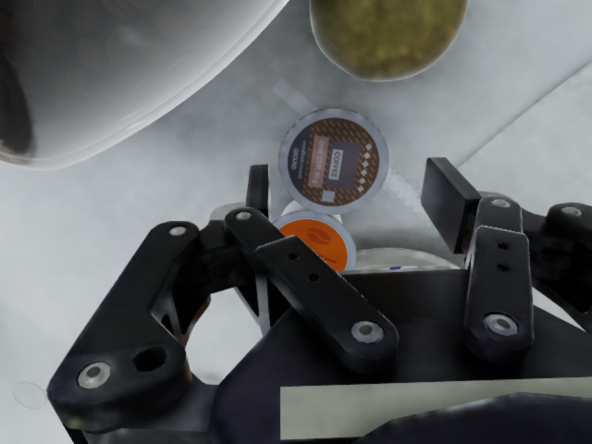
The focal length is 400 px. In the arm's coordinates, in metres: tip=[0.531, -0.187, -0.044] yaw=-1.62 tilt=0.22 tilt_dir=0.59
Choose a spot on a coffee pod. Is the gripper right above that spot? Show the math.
Coffee pod: at (345, 169)
Spot straight below the gripper: (344, 167)
Error right in the image ≈ 0.000 m
Error up in the image ≈ -0.001 m
Image right, in the arm's axes = (cos(yaw), sin(yaw)) = (cos(-1.62), sin(-1.62)) = (-0.049, -0.999)
Image up, in the arm's axes = (-sin(yaw), cos(yaw)) = (0.999, -0.049)
Move = error right * image right + error up * image up = 0.000 * (-0.049, -0.999) + (-0.001) * (0.999, -0.049) = (-0.001, 0.000) m
Goal = tip + move = (0.531, -0.187) + (-0.001, 0.000) = (0.530, -0.187) m
Length of the move = sqrt((-0.001)^2 + 0.000^2) = 0.001 m
Lined up (within 0.02 m)? 0.001 < 0.02, so yes
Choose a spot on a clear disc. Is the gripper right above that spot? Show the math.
Clear disc: at (37, 398)
Spot straight below the gripper: (344, 167)
Error right in the image ≈ -0.239 m
Error up in the image ≈ -0.195 m
Image right, in the arm's axes = (cos(yaw), sin(yaw)) = (cos(-1.62), sin(-1.62)) = (-0.049, -0.999)
Image up, in the arm's axes = (-sin(yaw), cos(yaw)) = (0.999, -0.049)
Move = error right * image right + error up * image up = -0.239 * (-0.049, -0.999) + (-0.195) * (0.999, -0.049) = (-0.183, 0.248) m
Goal = tip + move = (0.531, -0.187) + (-0.183, 0.248) = (0.348, 0.061) m
Length of the move = sqrt((-0.183)^2 + 0.248^2) = 0.308 m
Lined up (within 0.02 m)? 0.308 >= 0.02, so no
